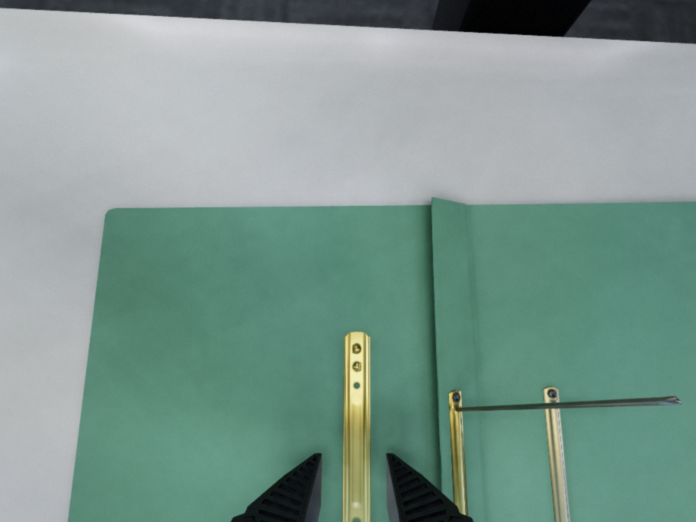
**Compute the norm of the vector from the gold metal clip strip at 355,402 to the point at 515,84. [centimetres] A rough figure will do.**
Roughly 26cm

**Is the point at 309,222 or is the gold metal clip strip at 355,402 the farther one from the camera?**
The point at 309,222

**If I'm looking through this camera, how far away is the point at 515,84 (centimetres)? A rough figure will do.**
Roughly 19cm

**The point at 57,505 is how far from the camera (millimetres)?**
Roughly 152mm

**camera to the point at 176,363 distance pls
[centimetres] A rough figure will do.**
Roughly 16cm

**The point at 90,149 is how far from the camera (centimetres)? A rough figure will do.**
Roughly 19cm

